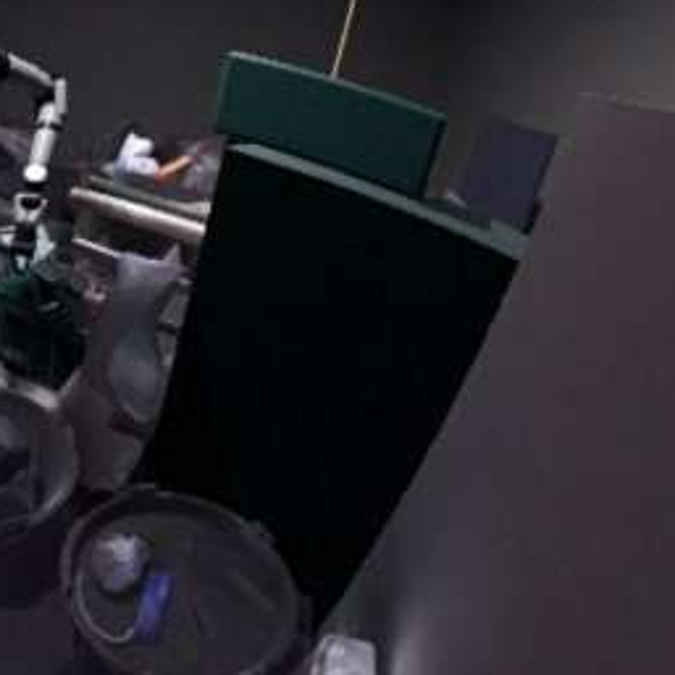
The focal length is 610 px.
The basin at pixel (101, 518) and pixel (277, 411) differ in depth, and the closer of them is the basin at pixel (101, 518).
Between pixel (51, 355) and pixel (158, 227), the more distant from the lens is pixel (51, 355).
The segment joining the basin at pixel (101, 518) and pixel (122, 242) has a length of 1.60 metres.
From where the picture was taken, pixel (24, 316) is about 1.77 metres away.
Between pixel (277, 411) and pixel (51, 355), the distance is 1.14 metres.
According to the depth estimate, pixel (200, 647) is 0.78 metres from the camera.
